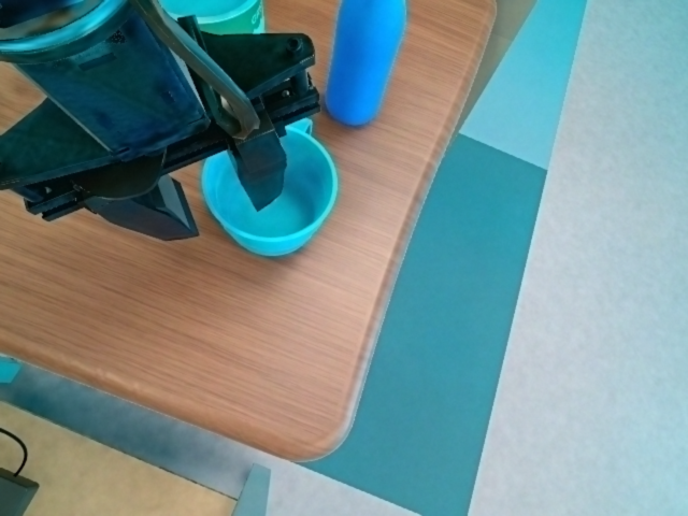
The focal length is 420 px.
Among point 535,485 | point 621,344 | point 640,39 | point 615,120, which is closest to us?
point 535,485

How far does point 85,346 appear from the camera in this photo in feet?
0.619

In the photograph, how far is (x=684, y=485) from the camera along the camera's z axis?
913 mm

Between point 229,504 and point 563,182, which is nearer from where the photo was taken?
point 229,504

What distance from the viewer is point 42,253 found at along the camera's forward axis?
0.653 feet

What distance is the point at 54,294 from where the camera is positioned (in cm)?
19.4

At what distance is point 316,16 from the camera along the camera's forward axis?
0.891 feet

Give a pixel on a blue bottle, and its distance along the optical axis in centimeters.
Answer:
[361,54], 19.6 centimeters

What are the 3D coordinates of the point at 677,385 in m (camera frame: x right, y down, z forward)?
(0.791, 0.302, 0.987)

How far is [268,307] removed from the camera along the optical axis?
0.677 ft

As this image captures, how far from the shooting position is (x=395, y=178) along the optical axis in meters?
0.241

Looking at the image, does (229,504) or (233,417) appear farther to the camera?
(229,504)

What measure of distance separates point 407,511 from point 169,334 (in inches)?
31.56

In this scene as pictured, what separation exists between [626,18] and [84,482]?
190.8 cm

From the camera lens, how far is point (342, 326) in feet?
0.685

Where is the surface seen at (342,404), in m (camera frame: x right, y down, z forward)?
(-0.001, 0.069, 0.197)

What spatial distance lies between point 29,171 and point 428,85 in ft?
0.739

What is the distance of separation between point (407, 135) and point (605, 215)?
3.573 ft
